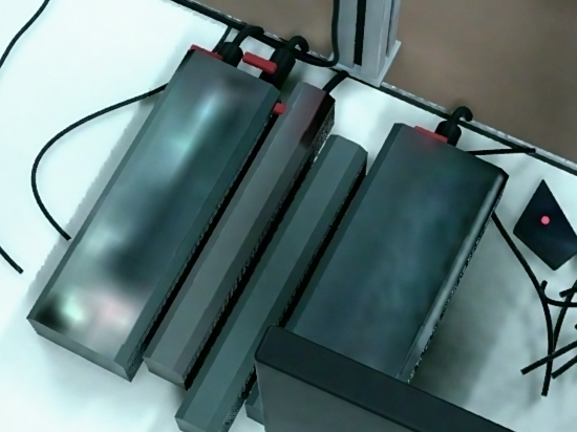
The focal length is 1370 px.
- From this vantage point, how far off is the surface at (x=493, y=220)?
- About 114.7 cm
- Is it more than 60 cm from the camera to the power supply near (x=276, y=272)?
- Yes
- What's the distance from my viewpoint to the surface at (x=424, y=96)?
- About 121.3 cm
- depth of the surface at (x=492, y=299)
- About 114.9 cm
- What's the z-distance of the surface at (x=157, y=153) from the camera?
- About 113.6 cm
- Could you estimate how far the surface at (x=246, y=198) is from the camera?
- About 112.1 cm
